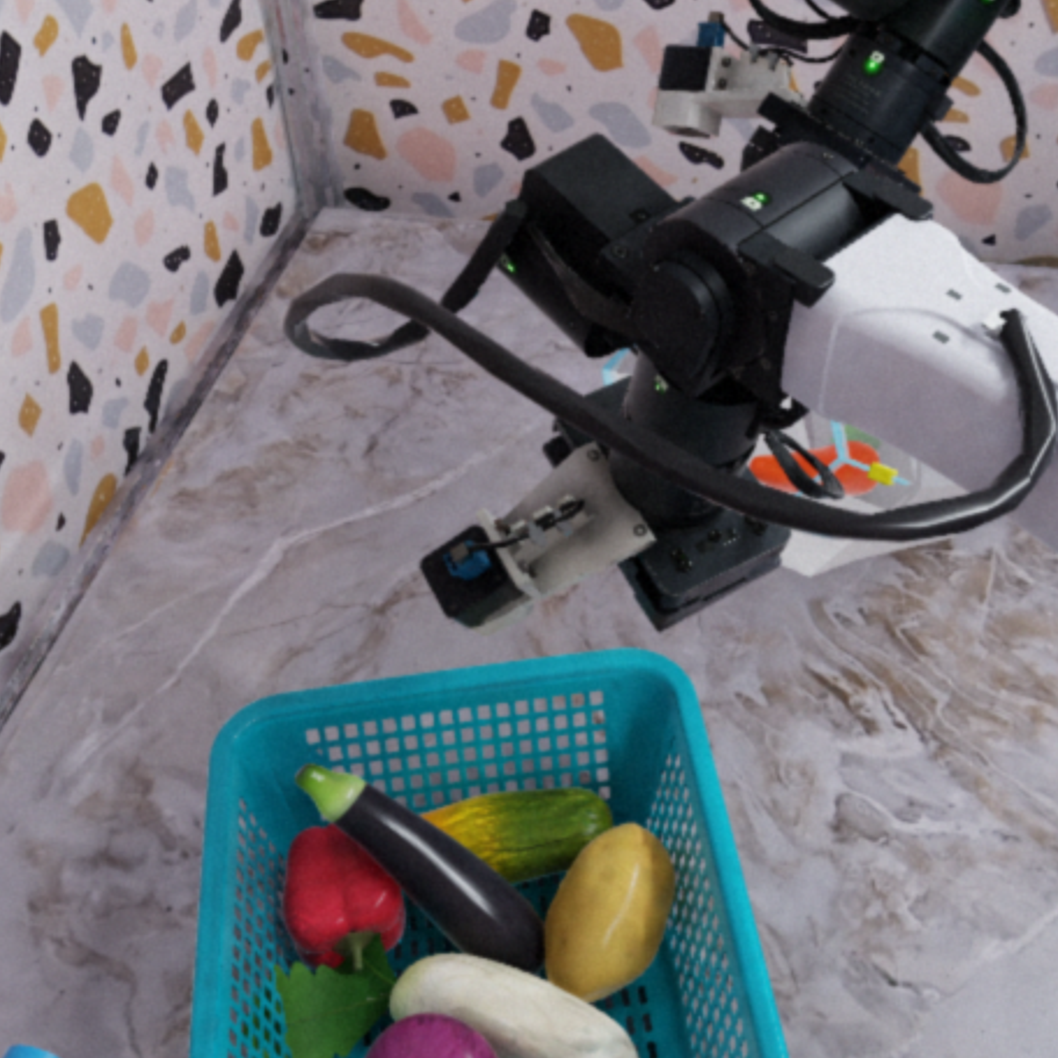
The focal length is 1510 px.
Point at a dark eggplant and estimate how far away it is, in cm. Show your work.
Pixel: (469, 887)
Endpoints: (338, 773), (540, 971)
Size in pixels = √((540 − 338)² + (971 − 773)²) = 283 px
Actual size ≈ 14.6 cm
Depth = focal length × actual size ÷ size in pixels = 1510 × 14.6 ÷ 283 = 77.9 cm
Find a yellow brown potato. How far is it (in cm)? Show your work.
Pixel: (595, 922)
Endpoints: (559, 887), (663, 939)
Size in pixels = √((663 − 559)² + (939 − 887)²) = 116 px
Actual size ≈ 5.9 cm
Depth = focal length × actual size ÷ size in pixels = 1510 × 5.9 ÷ 116 = 76.8 cm
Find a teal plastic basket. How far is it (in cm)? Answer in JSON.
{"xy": [653, 699], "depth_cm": 83.6}
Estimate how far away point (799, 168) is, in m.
0.52
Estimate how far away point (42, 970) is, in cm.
81.9
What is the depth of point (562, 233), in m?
0.59
